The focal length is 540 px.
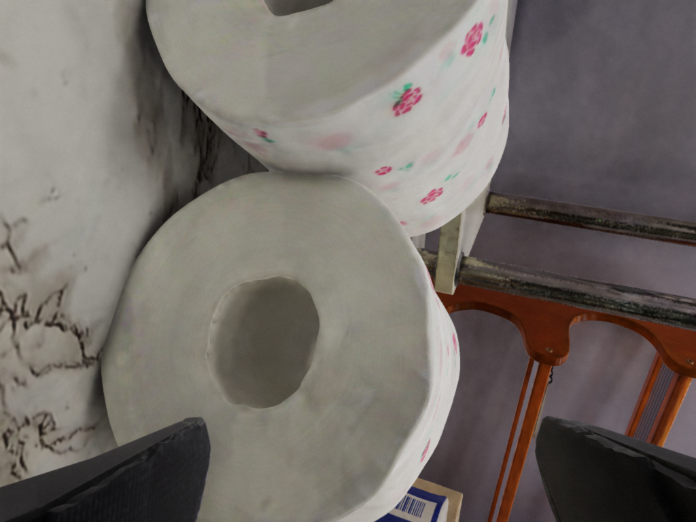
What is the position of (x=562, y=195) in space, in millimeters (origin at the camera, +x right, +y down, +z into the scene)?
(242, -74, 614)

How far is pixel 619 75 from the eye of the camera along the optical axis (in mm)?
537

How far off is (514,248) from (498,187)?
0.081 metres

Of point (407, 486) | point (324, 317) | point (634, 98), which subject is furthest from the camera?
point (634, 98)

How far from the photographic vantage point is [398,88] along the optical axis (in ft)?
0.444

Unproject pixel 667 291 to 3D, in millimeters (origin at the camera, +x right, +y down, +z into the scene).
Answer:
(366, 35, 622)

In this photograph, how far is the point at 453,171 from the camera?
0.651 feet

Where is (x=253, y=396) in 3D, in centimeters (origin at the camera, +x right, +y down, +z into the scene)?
(-3.4, 4.8, 19.3)

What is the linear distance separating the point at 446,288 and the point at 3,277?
37.2cm

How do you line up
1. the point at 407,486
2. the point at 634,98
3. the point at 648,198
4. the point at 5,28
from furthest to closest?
1. the point at 648,198
2. the point at 634,98
3. the point at 407,486
4. the point at 5,28

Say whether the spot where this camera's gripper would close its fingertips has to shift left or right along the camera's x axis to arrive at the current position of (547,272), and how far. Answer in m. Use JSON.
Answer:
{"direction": "right", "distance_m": 0.158}

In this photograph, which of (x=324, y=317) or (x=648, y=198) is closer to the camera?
(x=324, y=317)

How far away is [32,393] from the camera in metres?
0.154

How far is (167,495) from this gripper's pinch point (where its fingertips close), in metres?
0.045

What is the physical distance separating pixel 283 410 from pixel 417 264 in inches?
2.25

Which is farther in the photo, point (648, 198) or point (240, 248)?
point (648, 198)

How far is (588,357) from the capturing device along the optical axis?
702 mm

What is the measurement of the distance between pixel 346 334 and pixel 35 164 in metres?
0.094

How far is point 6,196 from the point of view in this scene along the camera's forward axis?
5.31 inches

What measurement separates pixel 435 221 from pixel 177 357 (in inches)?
4.65

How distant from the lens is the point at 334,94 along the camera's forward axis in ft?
0.449

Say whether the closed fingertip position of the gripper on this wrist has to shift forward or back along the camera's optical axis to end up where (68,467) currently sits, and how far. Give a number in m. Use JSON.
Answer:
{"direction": "back", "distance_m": 0.040}

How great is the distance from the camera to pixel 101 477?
0.073 metres

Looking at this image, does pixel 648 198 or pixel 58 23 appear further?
pixel 648 198

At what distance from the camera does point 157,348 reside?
0.171 m

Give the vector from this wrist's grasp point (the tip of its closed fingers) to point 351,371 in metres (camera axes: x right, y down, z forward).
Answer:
(-0.006, -0.001, 0.036)

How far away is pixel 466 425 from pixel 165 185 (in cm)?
74.8
